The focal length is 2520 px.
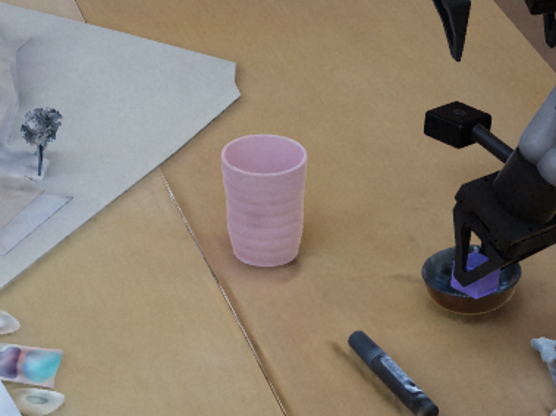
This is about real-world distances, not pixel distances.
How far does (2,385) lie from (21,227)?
304mm

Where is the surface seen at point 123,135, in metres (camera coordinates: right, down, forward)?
(-0.153, -0.072, 2.506)

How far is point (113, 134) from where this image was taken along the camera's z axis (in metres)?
2.508

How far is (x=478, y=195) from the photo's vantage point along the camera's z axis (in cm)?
206.2

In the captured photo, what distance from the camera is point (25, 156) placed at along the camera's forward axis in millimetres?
2460

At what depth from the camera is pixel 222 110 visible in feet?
8.387

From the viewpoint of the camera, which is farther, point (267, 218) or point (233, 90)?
point (233, 90)

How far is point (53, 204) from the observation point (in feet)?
7.807

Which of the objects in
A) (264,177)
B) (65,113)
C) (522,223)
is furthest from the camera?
(65,113)

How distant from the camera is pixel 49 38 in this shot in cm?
269.4

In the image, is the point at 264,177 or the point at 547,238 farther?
the point at 264,177

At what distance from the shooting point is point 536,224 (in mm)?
2065

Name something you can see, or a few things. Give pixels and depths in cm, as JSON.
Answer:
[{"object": "purple block", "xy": [487, 284], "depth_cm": 213.5}, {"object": "dark grey marker", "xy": [398, 387], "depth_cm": 210.2}, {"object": "off-white sticker", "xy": [43, 402], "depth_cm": 210.0}, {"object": "square sticker", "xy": [47, 362], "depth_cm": 215.2}, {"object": "pink plastic cup", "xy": [260, 204], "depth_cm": 225.4}]

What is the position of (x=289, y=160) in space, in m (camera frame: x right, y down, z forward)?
(0.011, -0.044, 2.301)

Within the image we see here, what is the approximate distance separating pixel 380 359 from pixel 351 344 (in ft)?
0.143

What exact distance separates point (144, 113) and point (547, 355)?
1.903ft

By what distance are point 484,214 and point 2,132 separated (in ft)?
2.093

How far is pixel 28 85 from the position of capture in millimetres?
2598
